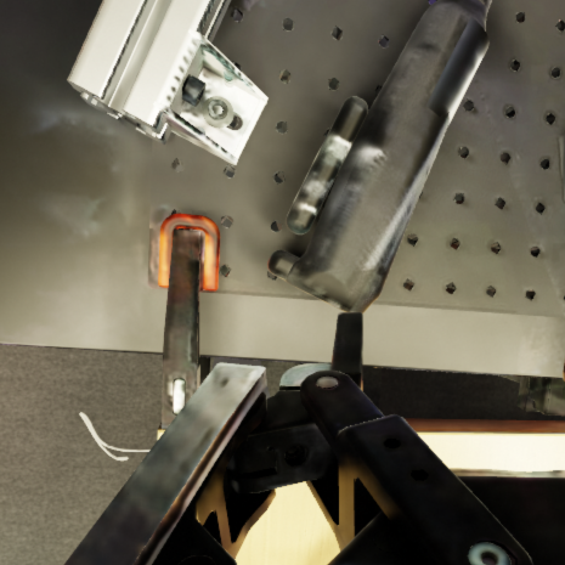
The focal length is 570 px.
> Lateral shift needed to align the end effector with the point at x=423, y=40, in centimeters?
0.3 centimetres to the left.
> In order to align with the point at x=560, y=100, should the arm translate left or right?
Right.
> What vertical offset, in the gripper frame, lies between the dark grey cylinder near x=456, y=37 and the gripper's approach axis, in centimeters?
8.3 centimetres up.
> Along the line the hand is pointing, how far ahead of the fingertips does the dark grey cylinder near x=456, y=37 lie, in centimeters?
15.9 centimetres.
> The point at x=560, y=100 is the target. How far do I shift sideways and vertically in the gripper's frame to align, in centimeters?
8.1 centimetres to the right, 5.2 centimetres up.
